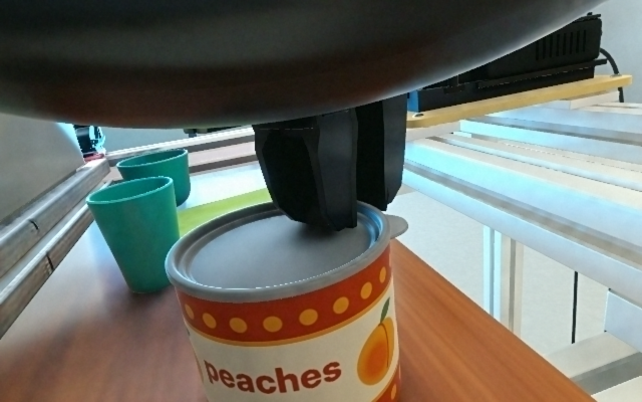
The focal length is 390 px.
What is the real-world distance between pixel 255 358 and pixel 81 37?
7.6cm

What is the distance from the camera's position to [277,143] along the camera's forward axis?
119 millimetres

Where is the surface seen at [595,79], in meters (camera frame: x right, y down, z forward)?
(0.243, -0.107, 0.350)

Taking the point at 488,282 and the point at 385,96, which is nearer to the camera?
the point at 385,96

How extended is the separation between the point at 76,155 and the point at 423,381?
0.356 meters

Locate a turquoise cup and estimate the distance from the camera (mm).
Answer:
(133, 215), 188 mm

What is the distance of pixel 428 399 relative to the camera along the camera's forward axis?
0.120 meters

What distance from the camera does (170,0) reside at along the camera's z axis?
1.66 inches

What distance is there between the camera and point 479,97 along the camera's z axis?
13.24 inches

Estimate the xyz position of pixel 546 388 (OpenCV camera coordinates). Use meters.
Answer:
(0.067, 0.056, 0.118)

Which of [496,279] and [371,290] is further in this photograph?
[496,279]

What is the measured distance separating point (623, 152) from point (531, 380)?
0.848ft

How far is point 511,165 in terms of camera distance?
0.674 ft

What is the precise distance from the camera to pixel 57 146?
1.043 ft

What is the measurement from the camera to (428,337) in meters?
0.146

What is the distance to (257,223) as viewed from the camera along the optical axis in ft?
0.458

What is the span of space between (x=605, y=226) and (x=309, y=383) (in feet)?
0.430
